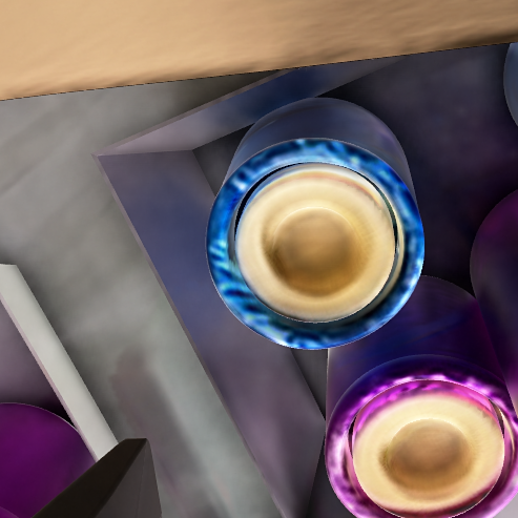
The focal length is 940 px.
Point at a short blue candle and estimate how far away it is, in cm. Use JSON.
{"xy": [284, 268], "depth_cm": 22.3}
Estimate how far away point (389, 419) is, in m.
0.226
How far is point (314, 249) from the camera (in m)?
0.226
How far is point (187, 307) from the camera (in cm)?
24.8
